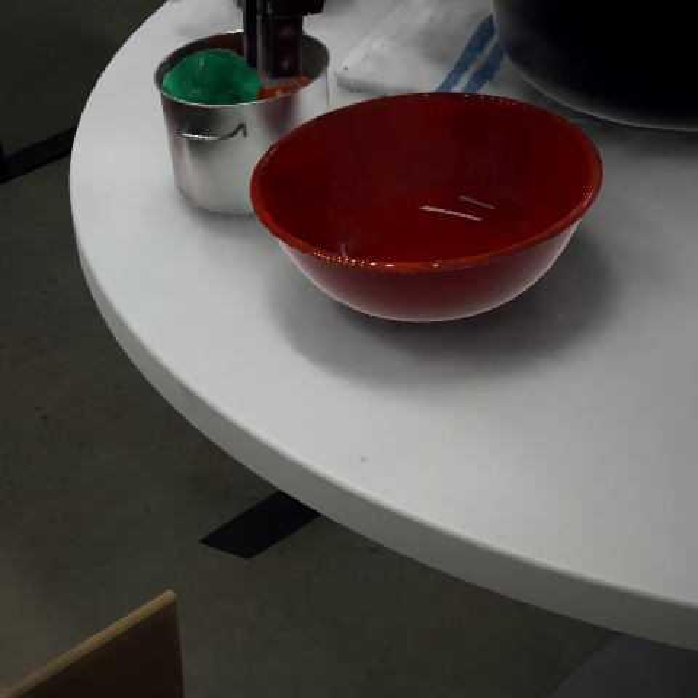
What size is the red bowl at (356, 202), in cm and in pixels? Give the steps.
Physical span ~ 15.0 cm
Edge pixels: (253, 207), (590, 207)
Span in pixels = 590 - 253 = 337 px
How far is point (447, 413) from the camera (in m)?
0.605
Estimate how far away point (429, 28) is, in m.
0.900
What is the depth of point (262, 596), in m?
1.493
